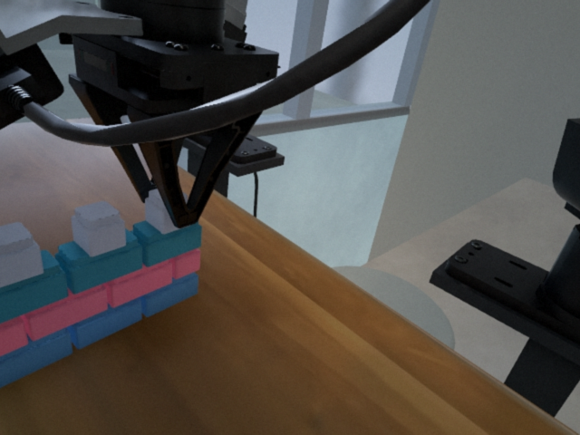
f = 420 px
[request] Need depth of the white toy block at (91, 223) from the camera.
[reply] 21.3 centimeters
[request] What distance is the blue toy block at (54, 349) from the camera at?
[reply] 22.7 centimeters
[request] Estimate how far from the lens the surface at (83, 43) is.
[reply] 19.6 centimeters
[request] Give the depth of the small pink toy block at (4, 341) relative to the camera.
[reply] 20.4 centimeters
